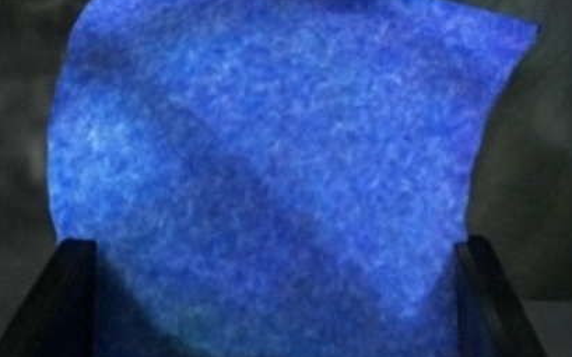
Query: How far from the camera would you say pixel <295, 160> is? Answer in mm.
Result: 90 millimetres
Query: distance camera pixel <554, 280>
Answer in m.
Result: 0.447 metres
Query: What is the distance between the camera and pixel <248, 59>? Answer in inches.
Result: 3.7 inches
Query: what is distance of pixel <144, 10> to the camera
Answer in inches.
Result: 3.8 inches
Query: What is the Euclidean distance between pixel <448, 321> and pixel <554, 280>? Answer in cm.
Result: 40.6 centimetres
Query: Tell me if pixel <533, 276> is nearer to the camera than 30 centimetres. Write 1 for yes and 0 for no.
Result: 0
